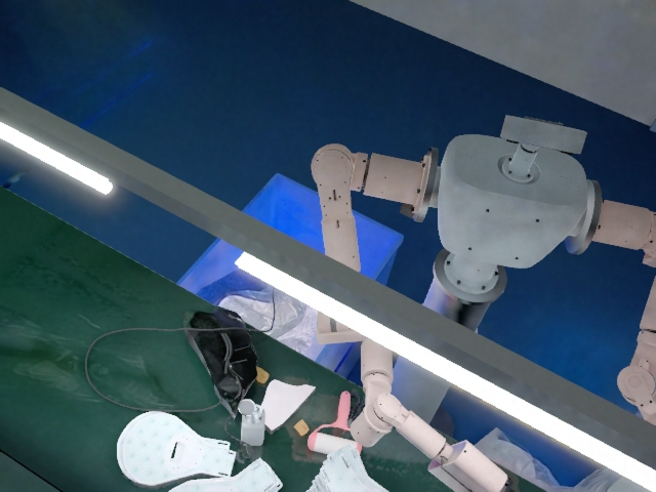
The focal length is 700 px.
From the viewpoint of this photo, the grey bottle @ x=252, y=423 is 1.64 metres away.
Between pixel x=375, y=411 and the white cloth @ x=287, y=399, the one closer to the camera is pixel x=375, y=411.
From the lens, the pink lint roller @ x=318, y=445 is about 1.70 metres away.
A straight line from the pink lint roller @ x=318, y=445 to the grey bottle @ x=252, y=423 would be 0.18 metres long.
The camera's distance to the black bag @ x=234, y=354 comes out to 1.80 metres.
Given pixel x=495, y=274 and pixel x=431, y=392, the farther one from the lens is pixel x=431, y=392.
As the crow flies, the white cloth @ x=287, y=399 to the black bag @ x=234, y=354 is 0.18 metres.
